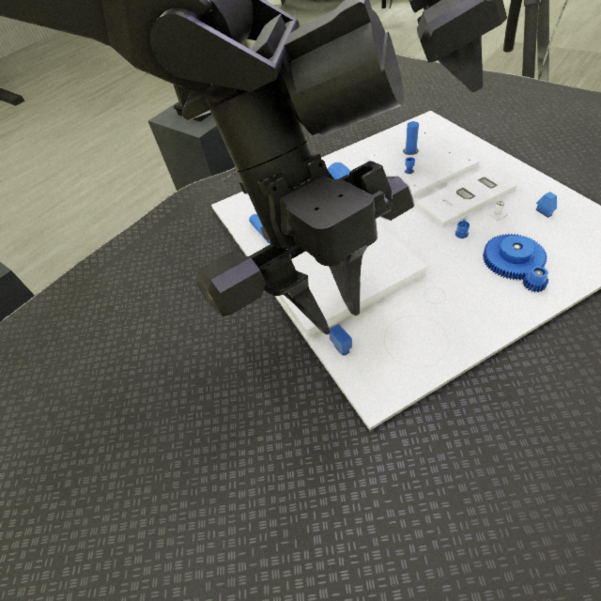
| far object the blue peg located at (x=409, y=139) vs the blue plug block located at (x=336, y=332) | blue peg |
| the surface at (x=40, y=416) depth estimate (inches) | 16.9 |
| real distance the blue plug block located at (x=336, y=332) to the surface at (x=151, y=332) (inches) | 8.3 |
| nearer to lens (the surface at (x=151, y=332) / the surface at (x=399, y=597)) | surface at (x=399, y=597) |
